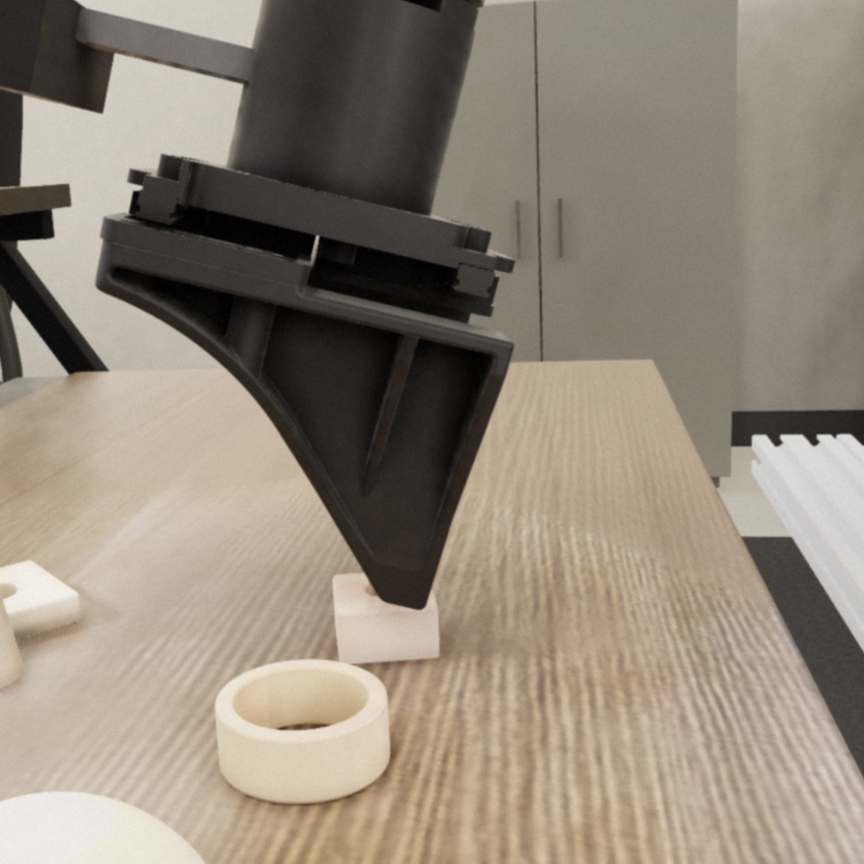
Relative to the camera, the light wooden ring seen at (x=328, y=688) sits at a depth of 27.9 cm.
From the image, the width of the light wooden ring seen at (x=328, y=688) is estimated at 3.9 cm.
